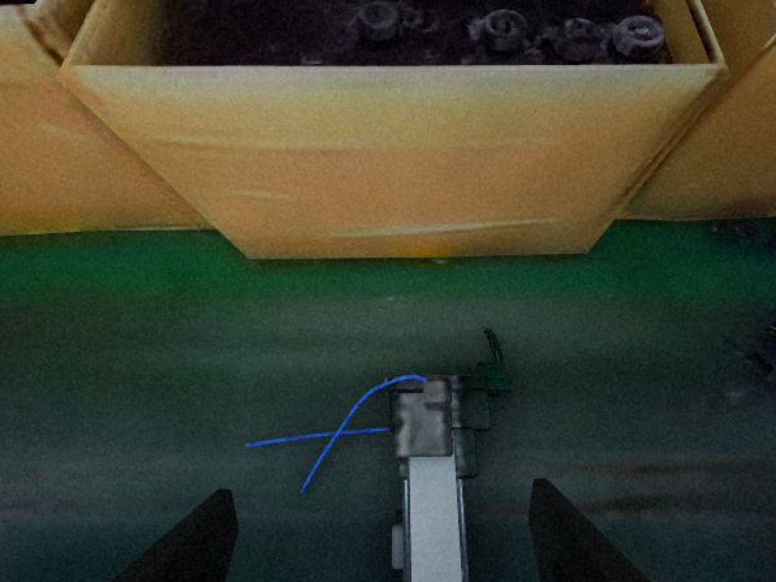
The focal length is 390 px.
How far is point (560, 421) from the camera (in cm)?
26.9
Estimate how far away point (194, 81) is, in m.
0.170
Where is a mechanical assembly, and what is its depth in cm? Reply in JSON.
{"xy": [442, 427], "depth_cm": 21.9}
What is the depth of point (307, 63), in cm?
20.6
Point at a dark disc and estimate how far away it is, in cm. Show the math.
Pixel: (581, 44)
Opposite edges: (554, 35), (600, 44)
Apparent size = √((600 − 554)² + (44 − 35)²) = 47 px
True size ≈ 2.1 cm
Depth = focal length × true size ÷ apparent size = 390 × 2.1 ÷ 47 = 17.4 cm
